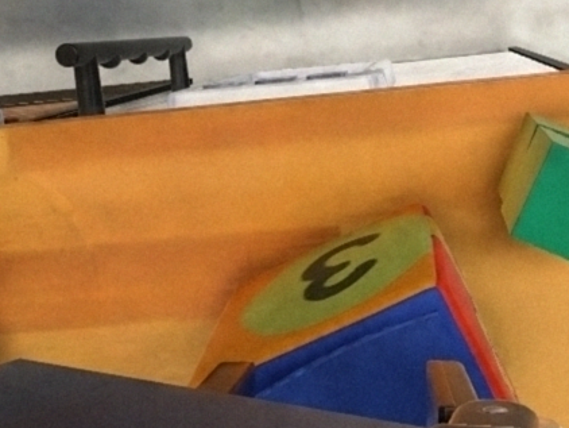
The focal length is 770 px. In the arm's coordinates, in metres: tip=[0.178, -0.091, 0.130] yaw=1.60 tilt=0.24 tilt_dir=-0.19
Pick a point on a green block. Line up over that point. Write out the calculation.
Green block: at (554, 182)
Spot straight below the gripper: (364, 306)
Offset right in the image ≈ 0.052 m
Offset up in the image ≈ 0.030 m
Image right, in the arm's axes = (cos(yaw), sin(yaw)) = (cos(1.60), sin(1.60)) = (-0.029, 1.000)
Image up, in the arm's axes = (-sin(yaw), cos(yaw)) = (-1.000, -0.029)
Move = offset right × image right + offset up × image up = 0.052 × (-0.029, 1.000) + 0.030 × (-1.000, -0.029) = (-0.032, 0.051) m
New position = tip + move = (0.178, -0.091) + (-0.032, 0.051) = (0.146, -0.040) m
Length of the move = √((-0.032)² + 0.051²) = 0.060 m
Lined up to begin with (within 0.02 m)? 0.060 ≥ 0.02, so no
